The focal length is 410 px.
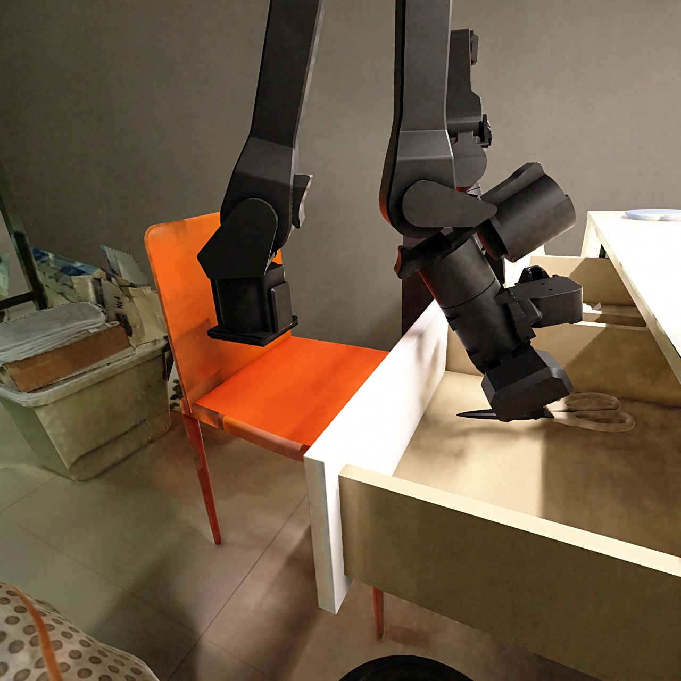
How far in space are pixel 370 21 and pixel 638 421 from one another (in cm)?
166.1

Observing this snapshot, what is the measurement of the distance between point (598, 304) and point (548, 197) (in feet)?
1.669

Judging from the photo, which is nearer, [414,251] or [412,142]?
[412,142]

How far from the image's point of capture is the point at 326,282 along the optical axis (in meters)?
1.995

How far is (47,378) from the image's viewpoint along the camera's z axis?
119.2 cm

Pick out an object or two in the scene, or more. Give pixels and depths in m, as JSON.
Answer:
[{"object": "scissors", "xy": [557, 409], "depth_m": 0.426}]

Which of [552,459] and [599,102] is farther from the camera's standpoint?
[599,102]

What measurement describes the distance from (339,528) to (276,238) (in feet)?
0.733

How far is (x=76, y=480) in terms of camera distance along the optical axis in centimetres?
128.5

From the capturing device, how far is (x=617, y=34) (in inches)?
48.39

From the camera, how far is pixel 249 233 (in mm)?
320

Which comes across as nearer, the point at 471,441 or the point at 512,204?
the point at 512,204

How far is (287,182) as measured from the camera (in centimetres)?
31.3

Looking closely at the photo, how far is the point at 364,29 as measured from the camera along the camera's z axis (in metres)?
1.516

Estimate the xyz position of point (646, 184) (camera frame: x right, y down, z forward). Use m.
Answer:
(1.003, -0.511, 1.332)

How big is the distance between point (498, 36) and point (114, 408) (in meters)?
1.763

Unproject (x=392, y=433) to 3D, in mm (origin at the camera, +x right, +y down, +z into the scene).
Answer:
(47, 84, 368)

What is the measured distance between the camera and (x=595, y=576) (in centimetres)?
20.9
